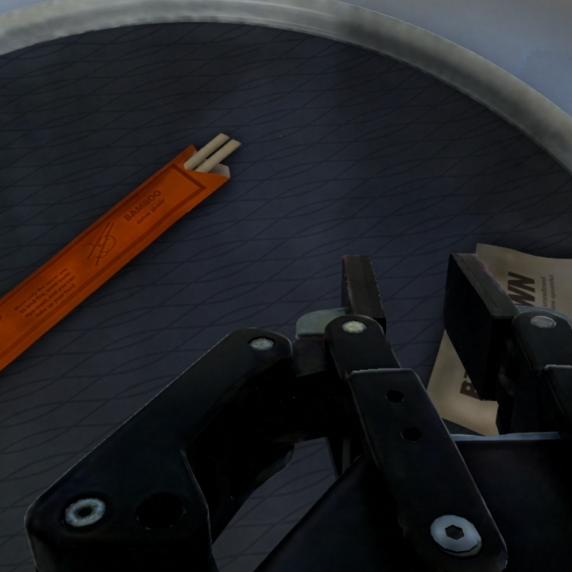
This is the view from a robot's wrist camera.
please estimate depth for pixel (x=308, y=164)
28.9 centimetres.
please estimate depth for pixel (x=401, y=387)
9.9 centimetres.
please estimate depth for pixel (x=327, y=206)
28.2 centimetres.
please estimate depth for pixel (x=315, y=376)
12.0 centimetres.
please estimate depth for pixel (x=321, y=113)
29.9 centimetres.
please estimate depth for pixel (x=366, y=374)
10.2 centimetres.
